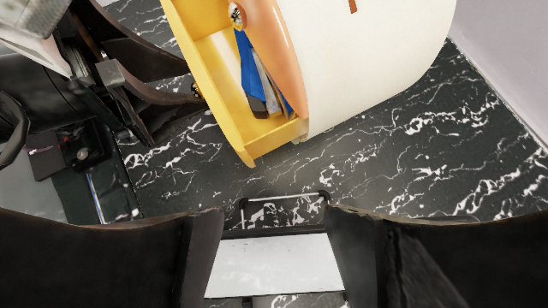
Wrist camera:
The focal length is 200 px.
- How far away does the stand at (x=326, y=193) sit from the point where this was shot? Answer in centimeters. Tell me briefly.
- The distance from the camera to the stand at (x=326, y=193) is 34 cm.
- Depth estimate for pixel (x=59, y=196), please. Answer in centimeters. Tell me briefly.
- In camera coordinates, pixel (x=59, y=196) has a depth of 36 cm.
- Is pixel (x=300, y=112) nearer than 23 cm to the camera or not? Yes or no?
- yes
- Not the pixel distance, the real one: how far is the stand at (x=326, y=193) from pixel (x=300, y=112)? Answer in centimeters. Tell me briefly.
- A straight line from the stand at (x=326, y=193) to pixel (x=300, y=112) would be 20 cm long.
- What's the z-distance of pixel (x=139, y=164) from the camera? Answer in centimeters. Tell me briefly.
- Seen from the camera, pixel (x=139, y=164) lies at a depth of 37 cm.
